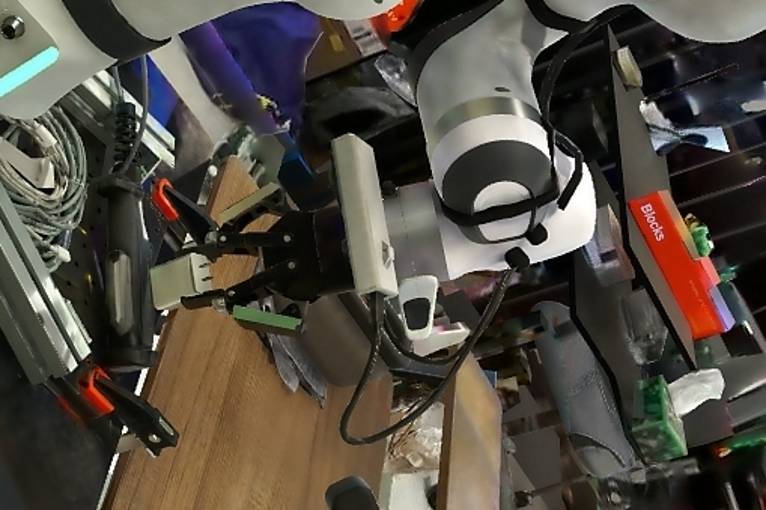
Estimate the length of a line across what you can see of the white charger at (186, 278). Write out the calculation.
Real span ≈ 5.4 cm
Edges: (152, 292), (208, 270)
Span in pixels = √((208 - 152)² + (292 - 270)²) = 60 px
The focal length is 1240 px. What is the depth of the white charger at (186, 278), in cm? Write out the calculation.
Depth = focal length · real span / span in pixels = 1240 · 5.4 / 60 = 111.6 cm
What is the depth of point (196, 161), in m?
1.403
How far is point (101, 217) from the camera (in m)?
1.183
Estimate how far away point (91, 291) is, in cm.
112.9
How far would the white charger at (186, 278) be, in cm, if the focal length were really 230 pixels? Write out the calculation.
Depth = focal length · real span / span in pixels = 230 · 5.4 / 60 = 20.7 cm
